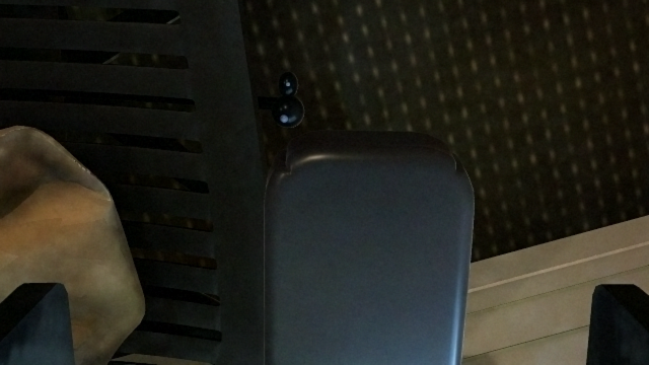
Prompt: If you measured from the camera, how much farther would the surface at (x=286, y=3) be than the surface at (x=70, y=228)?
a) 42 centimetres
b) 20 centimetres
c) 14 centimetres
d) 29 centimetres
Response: a

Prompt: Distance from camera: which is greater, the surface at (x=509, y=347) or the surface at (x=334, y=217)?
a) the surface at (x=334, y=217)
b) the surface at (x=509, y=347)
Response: b

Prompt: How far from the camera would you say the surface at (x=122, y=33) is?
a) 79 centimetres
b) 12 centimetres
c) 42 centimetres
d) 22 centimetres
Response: c

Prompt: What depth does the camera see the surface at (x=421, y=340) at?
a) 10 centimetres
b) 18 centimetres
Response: b

